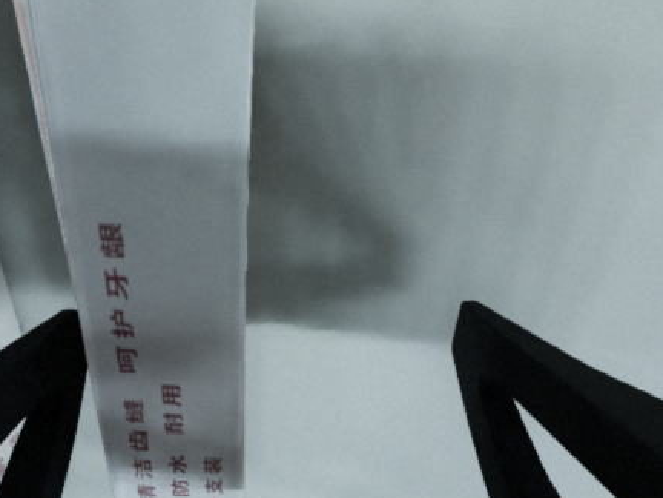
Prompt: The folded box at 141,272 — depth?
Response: About 8.6 centimeters.

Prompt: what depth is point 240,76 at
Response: About 7.0 centimeters.

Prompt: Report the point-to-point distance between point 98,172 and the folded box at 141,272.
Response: Just about 1.8 centimeters.

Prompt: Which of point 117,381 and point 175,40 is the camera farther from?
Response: I think point 117,381.

